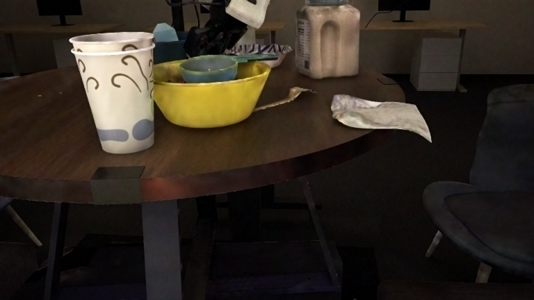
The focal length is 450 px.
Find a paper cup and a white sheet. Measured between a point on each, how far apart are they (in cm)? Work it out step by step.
Paper cup: pixel (108, 81), depth: about 47.2 cm
White sheet: pixel (352, 108), depth: about 64.0 cm
Gap in the image plane: about 28.6 cm
Depth gap = 64.0 - 47.2 = 16.8 cm
Distance = sqrt(gap in the image plane^2 + depth gap^2) = sqrt(28.6^2 + 16.8^2) = 33.2 cm
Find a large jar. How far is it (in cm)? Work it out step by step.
Location: (318, 23)
Edge pixels: (295, 39), (359, 39)
Apparent size = 359 - 295 = 64 px
True size: about 12.3 cm
Distance from the camera = focal length * true size / apparent size = 450 * 12.3 / 64 = 86.5 cm
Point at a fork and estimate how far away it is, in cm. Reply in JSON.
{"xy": [289, 97], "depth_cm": 71.3}
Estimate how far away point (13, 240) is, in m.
2.371
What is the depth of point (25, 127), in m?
0.613
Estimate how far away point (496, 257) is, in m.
1.434
